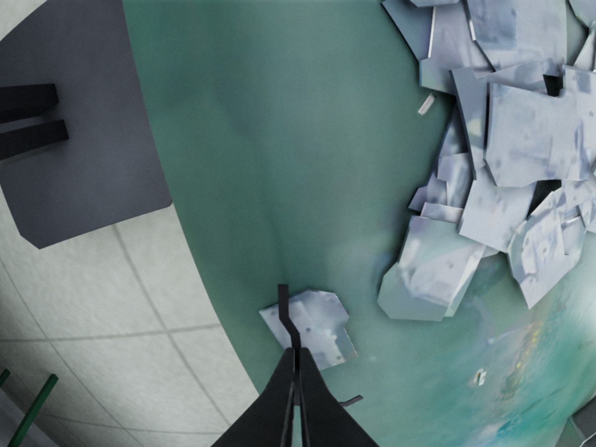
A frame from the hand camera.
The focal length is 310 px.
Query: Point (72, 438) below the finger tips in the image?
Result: yes
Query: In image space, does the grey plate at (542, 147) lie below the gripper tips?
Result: no
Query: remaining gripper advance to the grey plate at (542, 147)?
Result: roughly 0.010 m
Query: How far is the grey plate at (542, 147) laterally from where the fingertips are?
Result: right by 0.094 m
